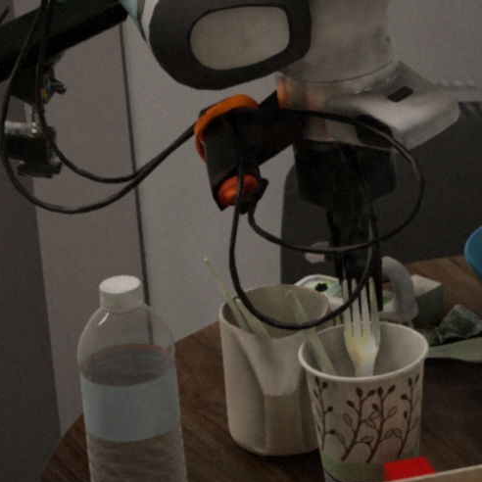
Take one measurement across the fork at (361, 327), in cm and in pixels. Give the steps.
Physical size ≈ 2.5 cm
Edge pixels: (344, 329), (379, 326)
Size in the image = √((379 - 344)² + (329 - 326)²) = 35 px
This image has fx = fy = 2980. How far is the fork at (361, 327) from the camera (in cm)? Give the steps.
Distance from the camera = focal length × physical size / size in the image = 2980 × 2.5 / 35 = 212.9 cm
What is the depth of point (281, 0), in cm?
204.6
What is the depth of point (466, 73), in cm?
372.2
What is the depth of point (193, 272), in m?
3.964
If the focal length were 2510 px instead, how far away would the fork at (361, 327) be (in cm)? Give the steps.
Distance from the camera = focal length × physical size / size in the image = 2510 × 2.5 / 35 = 179.3 cm
